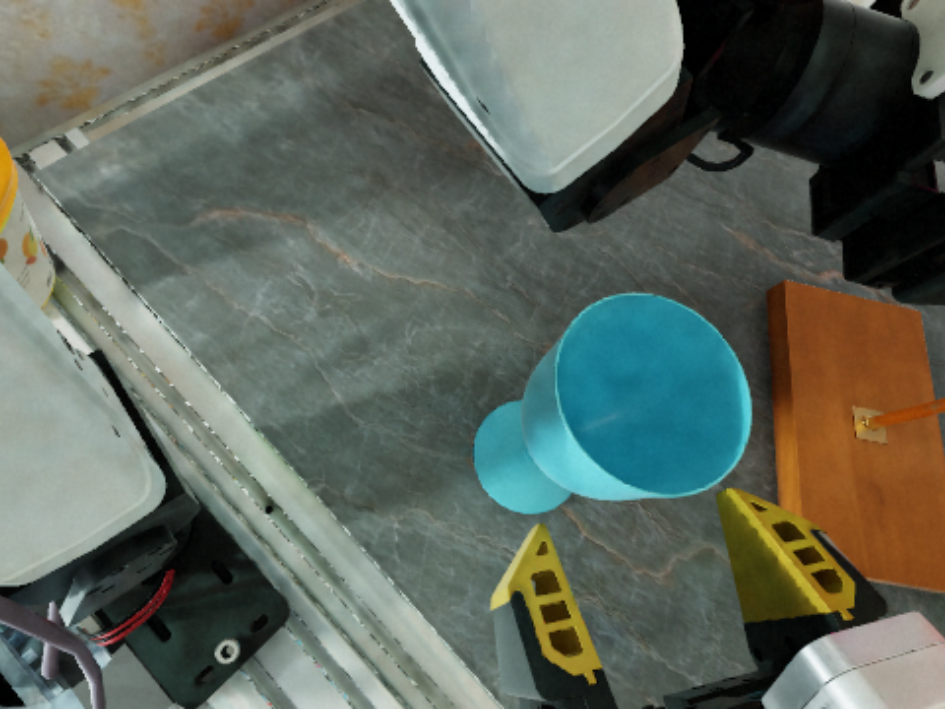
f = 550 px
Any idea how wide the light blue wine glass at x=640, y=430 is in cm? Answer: Maybe 8.1 centimetres.
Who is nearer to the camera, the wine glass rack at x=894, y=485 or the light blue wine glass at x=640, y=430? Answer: That would be the light blue wine glass.
